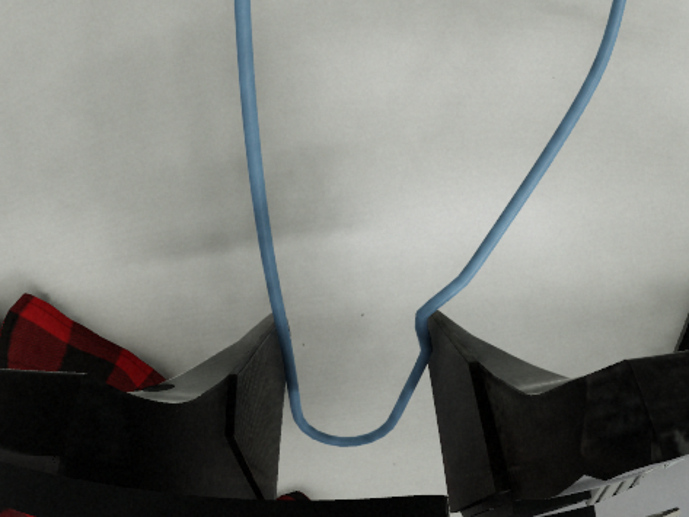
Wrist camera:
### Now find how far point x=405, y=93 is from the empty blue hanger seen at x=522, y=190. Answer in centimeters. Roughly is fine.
Approximately 8 centimetres

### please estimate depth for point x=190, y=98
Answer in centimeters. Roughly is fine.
Approximately 15 centimetres

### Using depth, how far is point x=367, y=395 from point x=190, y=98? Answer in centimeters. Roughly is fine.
Approximately 19 centimetres

